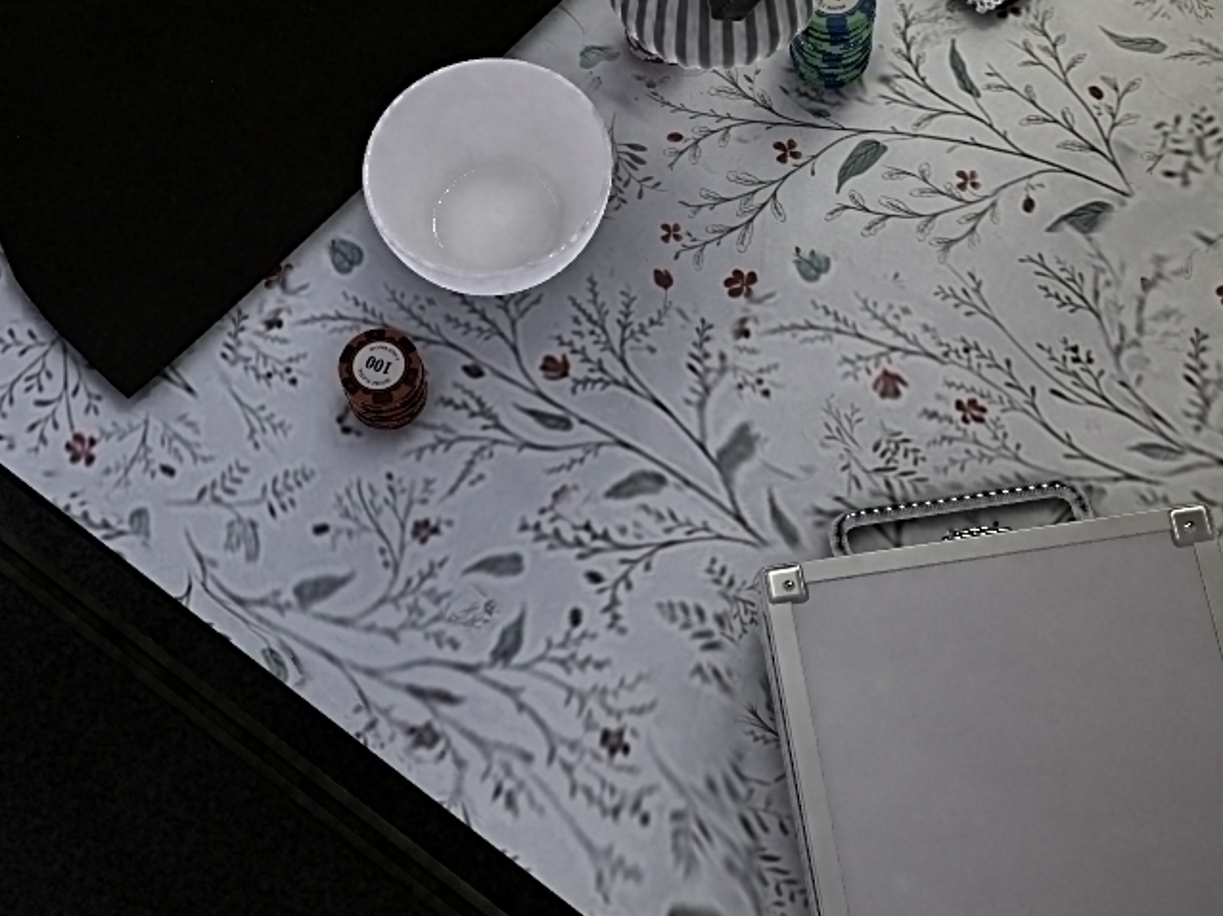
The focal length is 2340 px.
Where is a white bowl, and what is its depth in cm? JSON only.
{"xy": [528, 184], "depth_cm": 119.5}
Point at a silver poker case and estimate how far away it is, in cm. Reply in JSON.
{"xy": [1103, 792], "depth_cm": 99.0}
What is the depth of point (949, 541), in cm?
103.7
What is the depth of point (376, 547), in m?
1.14
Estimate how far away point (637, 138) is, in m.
1.20
